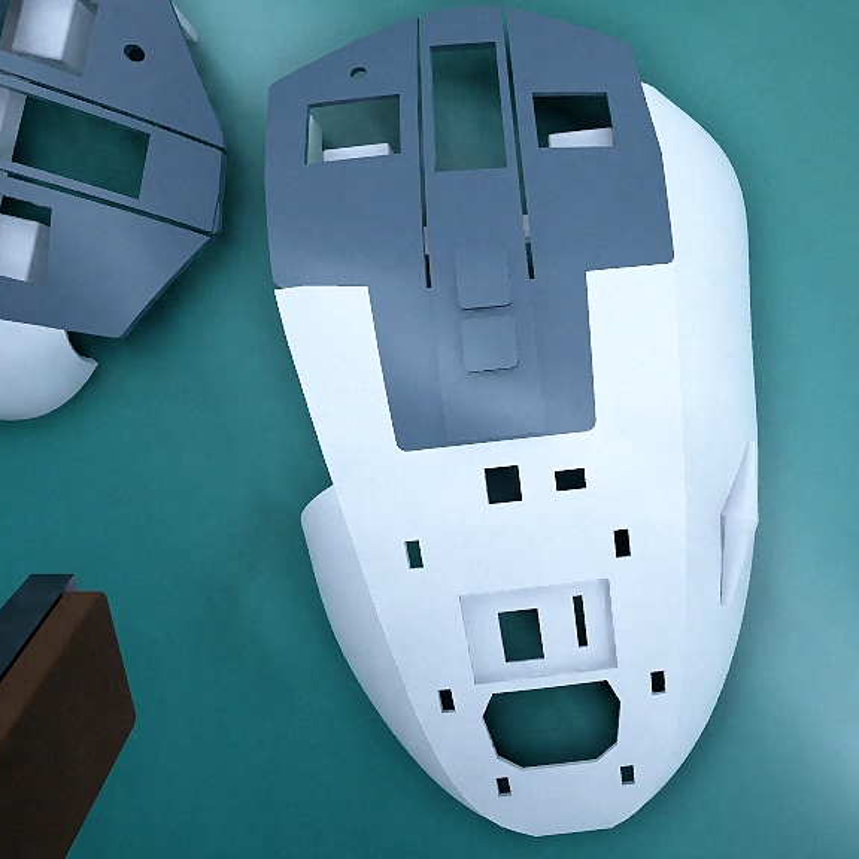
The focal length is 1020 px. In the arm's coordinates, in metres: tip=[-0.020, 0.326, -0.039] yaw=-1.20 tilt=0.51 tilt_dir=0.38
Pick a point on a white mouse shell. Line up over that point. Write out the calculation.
White mouse shell: at (35, 299)
Going straight down, the gripper lands at: (545, 604)
Offset right in the picture ~ -0.068 m
Offset up in the picture ~ 0.039 m
Picture right, in the arm's axes = (cos(yaw), sin(yaw)) = (cos(-1.20), sin(-1.20)) = (0.362, -0.932)
Picture up, in the arm's axes = (-sin(yaw), cos(yaw)) = (0.932, 0.362)
Move = offset right * picture right + offset up * picture up = -0.068 * (0.362, -0.932) + 0.039 * (0.932, 0.362) = (0.012, 0.077) m
New position = tip + move = (-0.020, 0.326) + (0.012, 0.077) = (-0.008, 0.403) m
Length of the move = sqrt(0.012**2 + 0.077**2) = 0.078 m
Lined up to begin with (within 0.02 m)? 0.078 >= 0.02, so no
